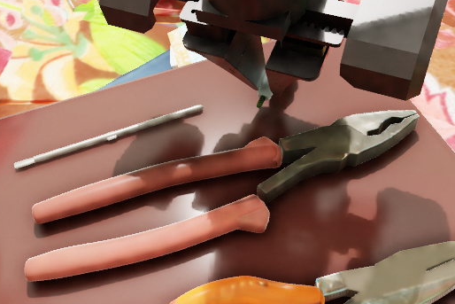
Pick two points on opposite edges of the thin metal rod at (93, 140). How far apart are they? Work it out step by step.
True size ≈ 13.3 cm
Edge pixels: (14, 166), (202, 106)
Apparent size = sqrt((202 - 14)^2 + (166 - 106)^2) = 197 px
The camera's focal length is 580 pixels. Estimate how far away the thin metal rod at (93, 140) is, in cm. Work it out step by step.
Distance = focal length * true size / apparent size = 580 * 13.3 / 197 = 39.2 cm
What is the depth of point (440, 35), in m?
0.57
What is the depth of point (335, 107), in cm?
39.5
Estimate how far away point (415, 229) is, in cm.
32.5
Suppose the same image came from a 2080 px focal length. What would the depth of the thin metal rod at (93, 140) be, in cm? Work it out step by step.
Distance = focal length * true size / apparent size = 2080 * 13.3 / 197 = 140.4 cm
